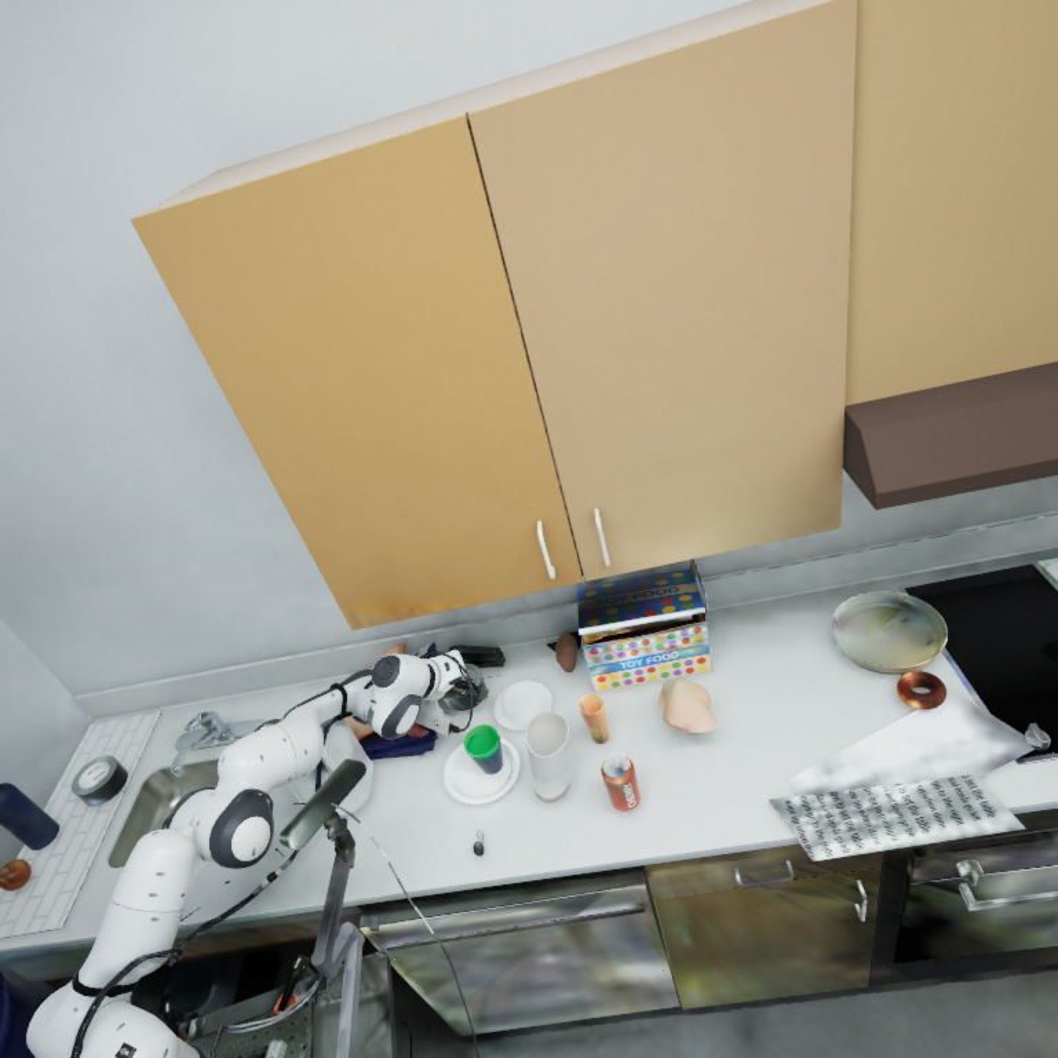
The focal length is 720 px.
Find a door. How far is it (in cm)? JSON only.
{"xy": [715, 276], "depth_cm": 99.1}
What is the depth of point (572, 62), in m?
1.053
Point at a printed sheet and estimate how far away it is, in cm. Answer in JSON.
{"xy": [813, 824], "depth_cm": 134.8}
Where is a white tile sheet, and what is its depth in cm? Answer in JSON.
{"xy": [48, 875], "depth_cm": 166.0}
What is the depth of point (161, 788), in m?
1.891
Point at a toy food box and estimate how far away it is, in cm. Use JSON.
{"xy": [661, 644], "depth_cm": 161.8}
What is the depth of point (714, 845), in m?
1.365
